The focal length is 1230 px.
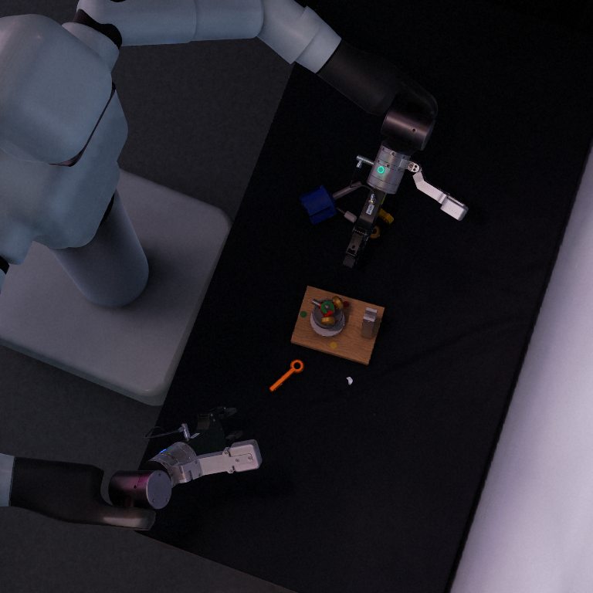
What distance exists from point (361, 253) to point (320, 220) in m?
0.10

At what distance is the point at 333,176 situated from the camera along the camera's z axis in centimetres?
238.0

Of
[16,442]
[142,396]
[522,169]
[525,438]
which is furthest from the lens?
[16,442]

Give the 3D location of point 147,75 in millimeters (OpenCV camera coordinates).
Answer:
(-392, -583, 3232)

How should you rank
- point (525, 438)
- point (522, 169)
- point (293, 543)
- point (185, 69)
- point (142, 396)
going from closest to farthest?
1. point (525, 438)
2. point (293, 543)
3. point (522, 169)
4. point (142, 396)
5. point (185, 69)

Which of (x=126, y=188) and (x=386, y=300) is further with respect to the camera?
(x=126, y=188)

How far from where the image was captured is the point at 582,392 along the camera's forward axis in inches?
56.35

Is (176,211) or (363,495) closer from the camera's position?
(363,495)

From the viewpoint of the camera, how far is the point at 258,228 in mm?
2360

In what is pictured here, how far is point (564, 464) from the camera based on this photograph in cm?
138.3

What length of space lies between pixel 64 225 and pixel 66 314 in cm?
94.8

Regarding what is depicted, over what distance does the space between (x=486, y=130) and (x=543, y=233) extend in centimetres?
23.2

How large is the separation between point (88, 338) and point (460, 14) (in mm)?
1100

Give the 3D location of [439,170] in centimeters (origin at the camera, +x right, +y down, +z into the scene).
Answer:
(27.8, -24.5, 237.8)

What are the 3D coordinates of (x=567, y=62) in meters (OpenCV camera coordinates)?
(0.536, -0.461, 2.420)

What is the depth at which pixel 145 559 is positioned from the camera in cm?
295.3

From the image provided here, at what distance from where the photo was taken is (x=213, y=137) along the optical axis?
3.19m

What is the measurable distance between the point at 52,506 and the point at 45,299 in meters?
1.07

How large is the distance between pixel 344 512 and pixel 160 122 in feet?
4.46

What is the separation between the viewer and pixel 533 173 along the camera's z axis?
2371mm

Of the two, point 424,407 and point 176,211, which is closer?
point 424,407

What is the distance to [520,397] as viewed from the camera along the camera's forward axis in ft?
7.02

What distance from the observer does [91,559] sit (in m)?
2.96
